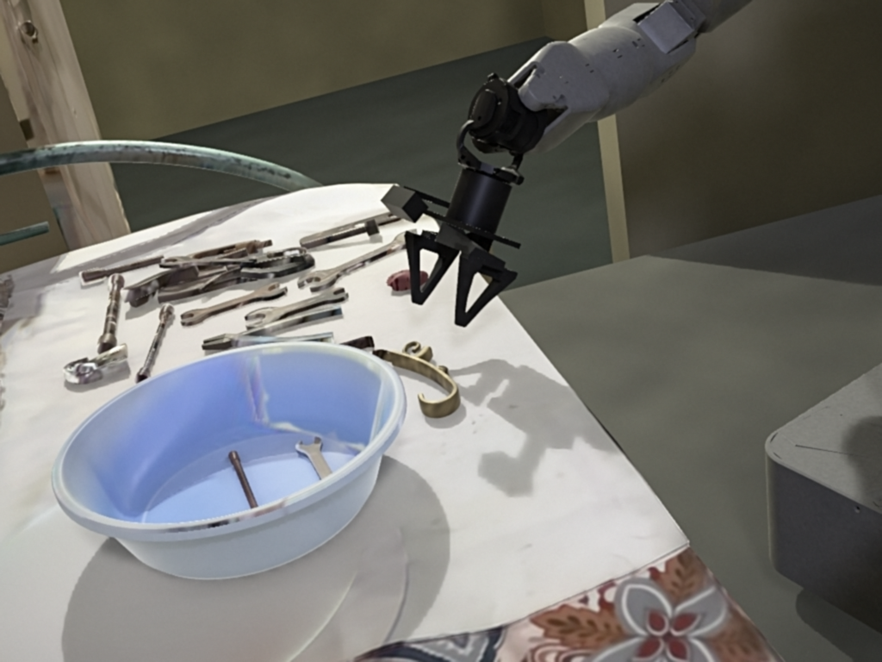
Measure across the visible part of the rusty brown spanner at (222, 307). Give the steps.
Real size: about 14.4 cm
Edges: (180, 322), (286, 286)
Apparent size = sqrt((286 - 180)^2 + (322 - 286)^2) = 112 px
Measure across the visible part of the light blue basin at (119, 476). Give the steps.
Real size: about 29.3 cm
Edges: (70, 518), (407, 406)
Apparent size = sqrt((407 - 70)^2 + (518 - 406)^2) = 355 px
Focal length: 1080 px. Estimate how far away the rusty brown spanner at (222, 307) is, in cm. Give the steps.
Distance from the camera = focal length * real size / apparent size = 1080 * 14.4 / 112 = 138.9 cm
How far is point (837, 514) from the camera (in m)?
1.314
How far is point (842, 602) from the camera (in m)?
1.372
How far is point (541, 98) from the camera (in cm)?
110.6
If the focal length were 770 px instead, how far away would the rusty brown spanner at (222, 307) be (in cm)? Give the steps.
Distance from the camera = focal length * real size / apparent size = 770 * 14.4 / 112 = 99.0 cm
